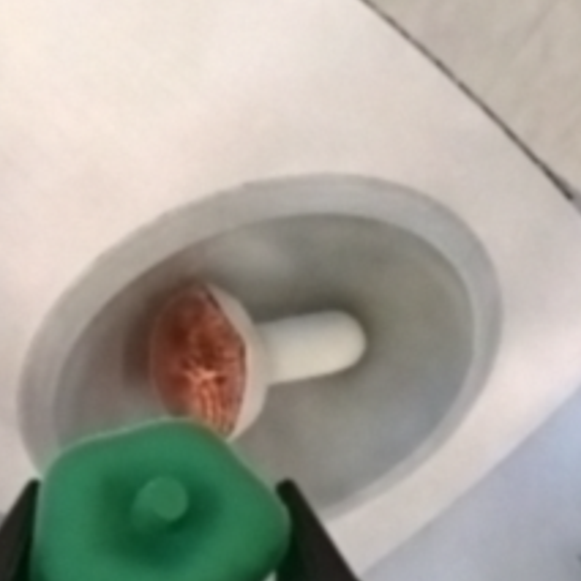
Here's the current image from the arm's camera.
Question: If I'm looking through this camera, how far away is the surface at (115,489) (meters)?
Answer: 0.096 m.

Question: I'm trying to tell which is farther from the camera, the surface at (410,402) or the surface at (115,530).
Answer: The surface at (410,402).

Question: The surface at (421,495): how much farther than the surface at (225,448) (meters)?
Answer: 0.167 m.

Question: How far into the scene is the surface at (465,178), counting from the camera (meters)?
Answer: 0.177 m.

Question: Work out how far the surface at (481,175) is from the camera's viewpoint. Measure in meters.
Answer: 0.179 m.

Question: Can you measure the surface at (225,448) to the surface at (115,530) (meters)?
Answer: 0.023 m.

